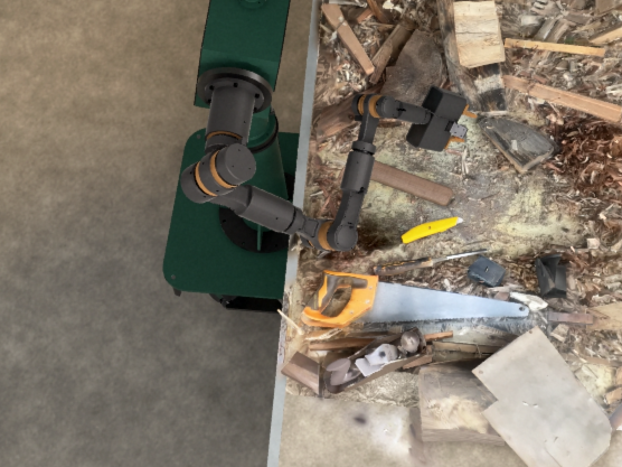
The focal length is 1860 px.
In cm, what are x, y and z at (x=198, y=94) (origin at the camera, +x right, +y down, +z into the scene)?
(-24.7, -30.5, 409.1)

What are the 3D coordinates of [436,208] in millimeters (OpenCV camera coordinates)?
(297, -58, 4384)

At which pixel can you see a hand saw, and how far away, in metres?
(371, 307), 4.246 metres

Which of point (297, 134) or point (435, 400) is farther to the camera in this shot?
point (297, 134)

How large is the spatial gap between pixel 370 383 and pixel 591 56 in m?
1.000

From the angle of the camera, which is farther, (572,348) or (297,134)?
(297,134)

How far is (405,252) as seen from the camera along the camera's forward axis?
4334 mm

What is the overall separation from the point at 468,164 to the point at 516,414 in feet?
2.258

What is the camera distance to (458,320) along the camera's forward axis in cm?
423.1

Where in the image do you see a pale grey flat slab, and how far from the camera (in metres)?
(529, 377), 4.090 metres

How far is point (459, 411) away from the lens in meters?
4.047

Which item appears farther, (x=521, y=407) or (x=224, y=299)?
(x=224, y=299)

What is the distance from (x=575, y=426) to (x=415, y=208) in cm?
67.5

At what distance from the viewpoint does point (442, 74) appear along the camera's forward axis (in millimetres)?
4532

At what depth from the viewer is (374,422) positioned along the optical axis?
4136 mm

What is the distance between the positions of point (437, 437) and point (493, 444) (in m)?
0.125

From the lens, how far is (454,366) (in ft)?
13.524

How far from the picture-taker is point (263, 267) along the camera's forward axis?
4.867 metres

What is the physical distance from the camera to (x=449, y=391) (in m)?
4.067
